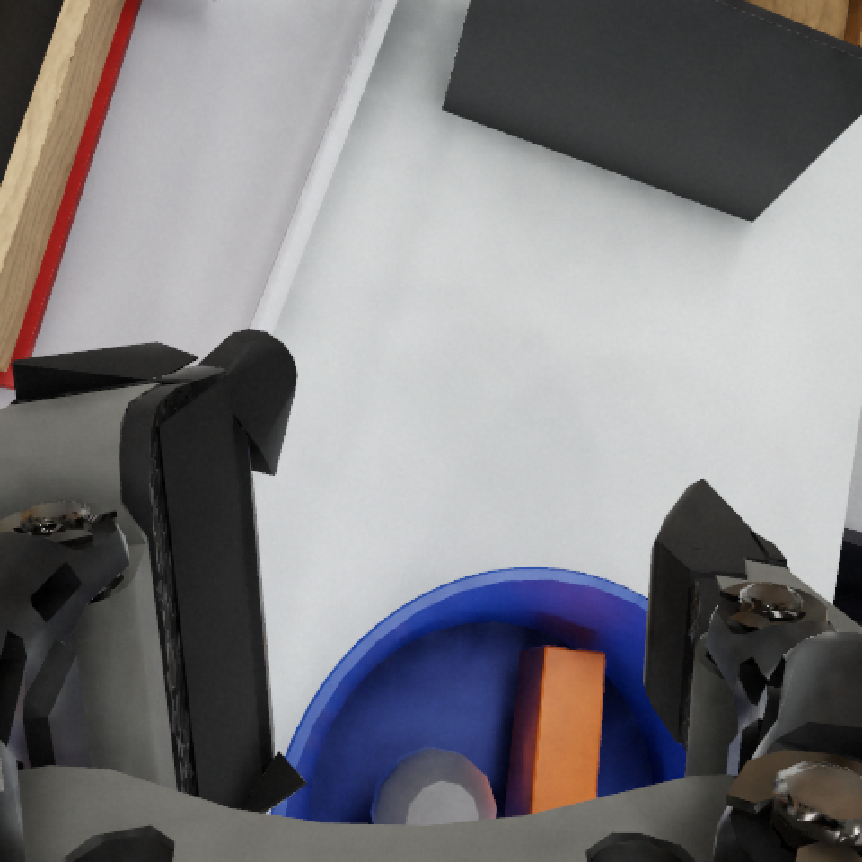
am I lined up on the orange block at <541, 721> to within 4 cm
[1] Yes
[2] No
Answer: [2] No
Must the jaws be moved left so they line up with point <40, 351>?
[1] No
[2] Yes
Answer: [2] Yes
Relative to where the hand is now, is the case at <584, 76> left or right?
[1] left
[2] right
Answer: [2] right
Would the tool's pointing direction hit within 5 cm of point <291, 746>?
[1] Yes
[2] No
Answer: [2] No
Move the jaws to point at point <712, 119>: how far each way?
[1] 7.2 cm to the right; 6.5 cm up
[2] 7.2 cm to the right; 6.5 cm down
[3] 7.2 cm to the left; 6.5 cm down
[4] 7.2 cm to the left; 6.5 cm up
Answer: [1] 7.2 cm to the right; 6.5 cm up
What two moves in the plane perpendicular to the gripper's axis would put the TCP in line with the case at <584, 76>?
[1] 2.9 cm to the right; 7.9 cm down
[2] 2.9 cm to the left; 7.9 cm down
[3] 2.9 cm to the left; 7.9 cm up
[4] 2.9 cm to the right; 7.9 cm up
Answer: [4] 2.9 cm to the right; 7.9 cm up
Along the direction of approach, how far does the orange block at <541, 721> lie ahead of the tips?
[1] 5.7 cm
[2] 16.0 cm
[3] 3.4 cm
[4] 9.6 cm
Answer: [4] 9.6 cm
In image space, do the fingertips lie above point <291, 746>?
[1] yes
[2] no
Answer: [1] yes
